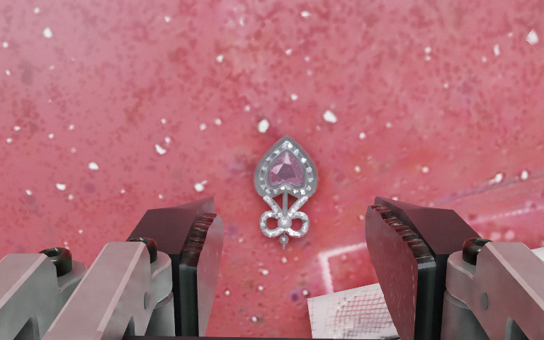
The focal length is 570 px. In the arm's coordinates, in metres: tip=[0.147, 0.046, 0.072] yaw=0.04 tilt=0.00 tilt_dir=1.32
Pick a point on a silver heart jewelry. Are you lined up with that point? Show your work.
Silver heart jewelry: at (270, 170)
Going straight down, the gripper lands at: (291, 186)
Offset right in the picture ≈ -0.007 m
Offset up in the picture ≈ 0.005 m
Picture right, in the arm's axes = (cos(yaw), sin(yaw)) = (cos(0.04), sin(0.04)) = (0.999, 0.040)
Picture up, in the arm's axes = (-sin(yaw), cos(yaw)) = (-0.040, 0.999)
Move = offset right · picture right + offset up · picture up = -0.007 · (0.999, 0.040) + 0.005 · (-0.040, 0.999) = (-0.007, 0.005) m
Goal = tip + move = (0.147, 0.046) + (-0.007, 0.005) = (0.140, 0.051) m
Length of the move = √((-0.007)² + 0.005²) = 0.009 m
Lined up (within 0.02 m)? 0.009 < 0.02, so yes
